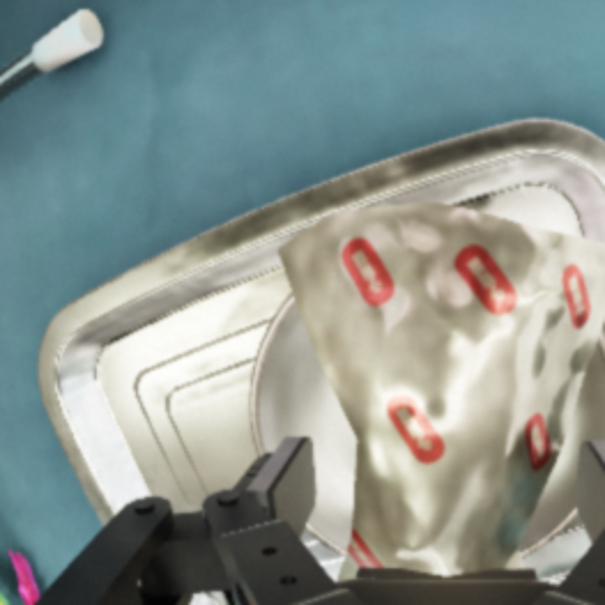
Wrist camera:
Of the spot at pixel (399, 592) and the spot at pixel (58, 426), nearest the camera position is the spot at pixel (399, 592).
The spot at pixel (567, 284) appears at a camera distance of 11 centimeters.
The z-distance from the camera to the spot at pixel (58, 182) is 22 centimeters.
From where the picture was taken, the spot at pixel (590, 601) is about 6 centimeters away.
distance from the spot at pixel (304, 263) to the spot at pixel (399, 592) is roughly 8 centimeters
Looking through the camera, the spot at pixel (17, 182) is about 23 centimeters away.
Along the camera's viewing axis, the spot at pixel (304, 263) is 13 centimeters out.
